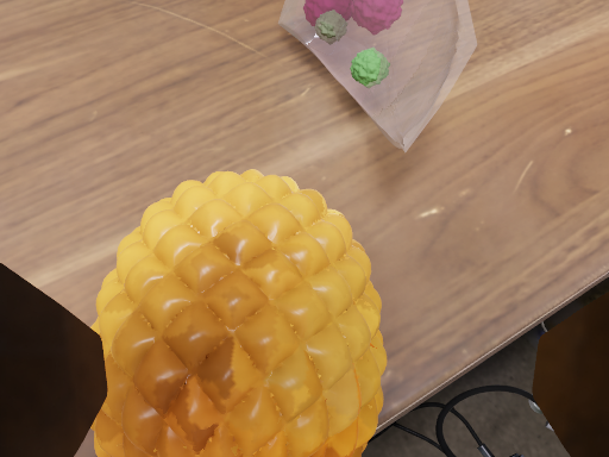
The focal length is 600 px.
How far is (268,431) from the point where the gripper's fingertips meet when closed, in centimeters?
4.0

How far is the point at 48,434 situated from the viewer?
0.270 ft

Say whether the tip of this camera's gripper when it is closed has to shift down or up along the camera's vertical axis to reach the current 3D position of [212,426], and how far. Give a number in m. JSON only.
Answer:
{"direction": "down", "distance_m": 0.021}

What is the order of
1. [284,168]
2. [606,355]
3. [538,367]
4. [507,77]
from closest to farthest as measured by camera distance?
[606,355]
[538,367]
[284,168]
[507,77]

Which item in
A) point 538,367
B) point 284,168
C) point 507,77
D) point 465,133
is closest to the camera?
point 538,367

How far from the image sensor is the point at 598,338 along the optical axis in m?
0.082

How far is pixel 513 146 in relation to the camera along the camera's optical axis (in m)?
0.288

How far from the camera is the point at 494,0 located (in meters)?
0.342

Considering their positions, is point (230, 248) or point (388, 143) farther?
point (388, 143)

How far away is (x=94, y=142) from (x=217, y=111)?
5.6 centimetres

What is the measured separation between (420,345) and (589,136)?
146 mm

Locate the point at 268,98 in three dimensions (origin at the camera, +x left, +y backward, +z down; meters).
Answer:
(0.017, -0.287, -0.062)

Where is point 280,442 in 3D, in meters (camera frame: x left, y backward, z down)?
(0.006, -0.139, 0.049)

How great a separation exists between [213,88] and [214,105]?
0.010 m

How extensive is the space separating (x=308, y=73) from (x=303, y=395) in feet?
0.647

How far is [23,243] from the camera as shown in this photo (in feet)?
0.773

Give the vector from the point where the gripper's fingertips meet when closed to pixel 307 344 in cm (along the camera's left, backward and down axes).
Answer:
(0.2, -4.0, 0.5)

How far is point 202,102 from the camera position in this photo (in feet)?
0.923

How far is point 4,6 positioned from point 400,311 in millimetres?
242

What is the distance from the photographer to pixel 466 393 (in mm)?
666

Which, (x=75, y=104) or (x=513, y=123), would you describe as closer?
(x=75, y=104)

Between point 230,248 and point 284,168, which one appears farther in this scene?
point 284,168

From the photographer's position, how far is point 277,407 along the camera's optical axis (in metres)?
0.138

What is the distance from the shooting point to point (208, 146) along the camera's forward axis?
0.882 ft

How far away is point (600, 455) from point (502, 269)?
0.577ft

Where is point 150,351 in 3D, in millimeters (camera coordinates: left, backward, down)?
(36, -140, 29)

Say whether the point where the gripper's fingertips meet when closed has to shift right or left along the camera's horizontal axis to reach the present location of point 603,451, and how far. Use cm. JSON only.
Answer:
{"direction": "right", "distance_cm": 3.8}
